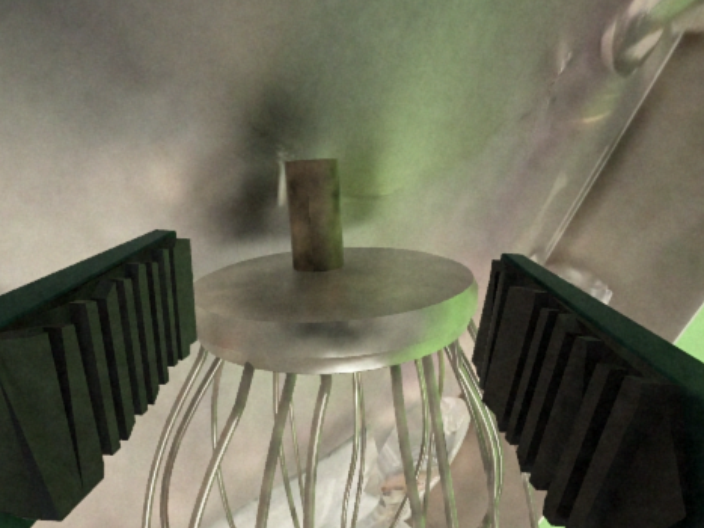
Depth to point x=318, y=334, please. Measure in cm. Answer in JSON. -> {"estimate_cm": 11}
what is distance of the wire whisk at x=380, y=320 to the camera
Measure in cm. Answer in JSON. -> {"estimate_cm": 12}
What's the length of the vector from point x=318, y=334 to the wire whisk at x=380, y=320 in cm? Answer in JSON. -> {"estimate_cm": 2}
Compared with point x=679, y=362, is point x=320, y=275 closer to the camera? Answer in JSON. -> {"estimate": false}
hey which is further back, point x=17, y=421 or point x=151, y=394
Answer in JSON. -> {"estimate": "point x=151, y=394"}
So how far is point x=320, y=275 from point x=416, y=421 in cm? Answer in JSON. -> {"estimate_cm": 32}
